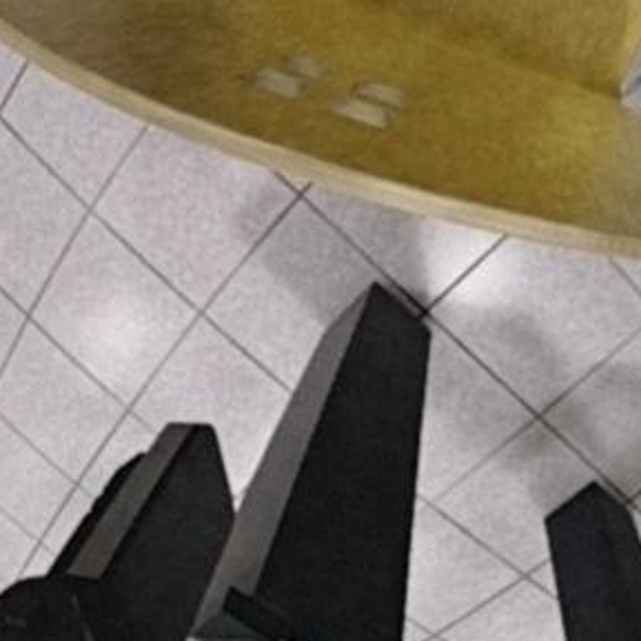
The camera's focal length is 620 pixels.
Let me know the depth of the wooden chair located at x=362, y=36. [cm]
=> 35.4 cm
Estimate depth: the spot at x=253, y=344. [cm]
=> 118.2 cm
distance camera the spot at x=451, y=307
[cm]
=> 107.6 cm
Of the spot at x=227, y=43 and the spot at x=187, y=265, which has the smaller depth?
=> The spot at x=227, y=43
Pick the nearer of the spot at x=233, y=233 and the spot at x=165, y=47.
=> The spot at x=165, y=47
